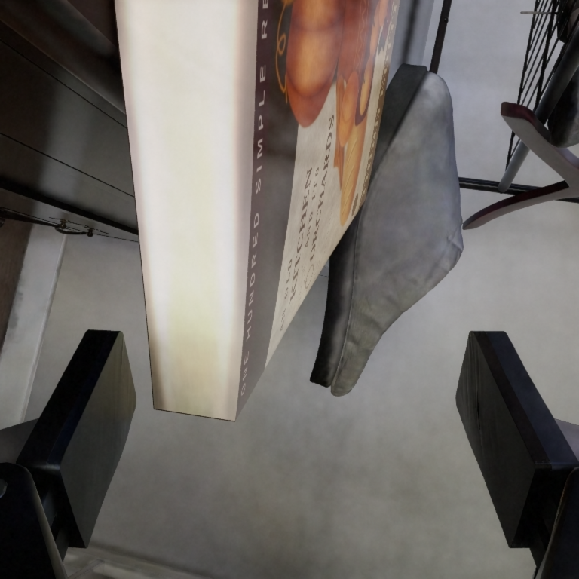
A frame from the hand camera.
- Measure the gap from the fingertips to the black wire rack at pixel [562, 76].
[a] 7.3 inches
[b] 15.5 inches
- [b] 15.5 inches
- I need to point straight at the book at pixel [274, 127]. How much left/right, how much up/down?
[a] left: 0.2 inches, down: 1.7 inches
[b] left: 0.2 inches, up: 1.7 inches
- [b] left: 0.2 inches, up: 1.7 inches
- Check whether the spot at pixel [350, 196] sits less than 3 inches away from the jaw tips.
[a] Yes
[b] No
- [b] No
- How far should you strafe to line up with the spot at pixel [6, 49]?
[a] right: 3.0 inches
[b] left: 3.0 inches
- [b] left: 3.0 inches
- how far to the spot at pixel [323, 16] from gripper tips in each direction
[a] right: 0.3 inches, up: 2.5 inches, forward: 2.4 inches
[b] right: 0.3 inches, down: 2.5 inches, forward: 2.4 inches
- [a] right: 0.3 inches, up: 2.5 inches, forward: 2.4 inches
- According to the camera on the gripper, do we move up or down to point at the spot at pixel [6, 49]?
[a] up
[b] down
- [a] up
- How far off is the book at pixel [274, 127] from whoever took this picture?
[a] 3.4 inches
[b] 4.9 inches
- [b] 4.9 inches
